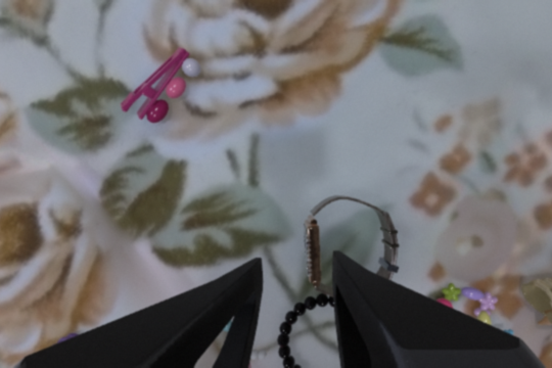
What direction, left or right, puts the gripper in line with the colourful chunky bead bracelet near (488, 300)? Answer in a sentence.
Horizontally, the colourful chunky bead bracelet near (488, 300) is offset from the gripper to the right.
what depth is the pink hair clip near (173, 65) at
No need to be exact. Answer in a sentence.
The pink hair clip near (173, 65) is at a depth of 16 cm.
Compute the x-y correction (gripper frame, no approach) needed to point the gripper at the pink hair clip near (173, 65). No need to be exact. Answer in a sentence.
The sideways and vertical offset from the gripper's axis to the pink hair clip near (173, 65) is 8 cm left and 9 cm up.
